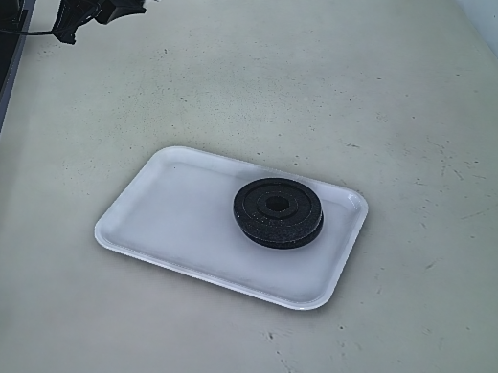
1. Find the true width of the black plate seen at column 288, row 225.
94 mm.
